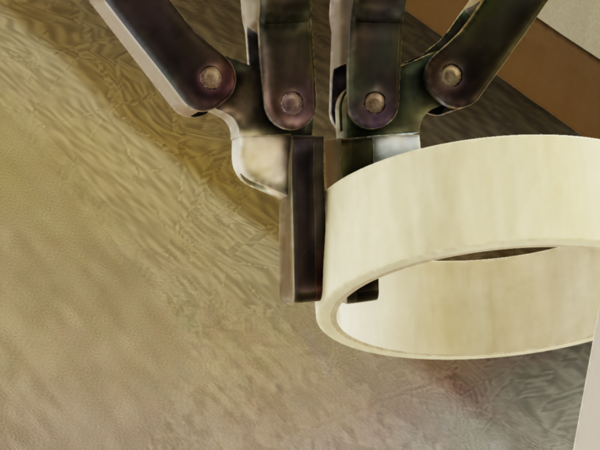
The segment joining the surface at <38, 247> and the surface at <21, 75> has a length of 0.33 m.
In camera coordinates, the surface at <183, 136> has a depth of 2.39 m.
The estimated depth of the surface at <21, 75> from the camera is 2.47 m.
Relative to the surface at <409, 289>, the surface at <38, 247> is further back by 1.63 m.
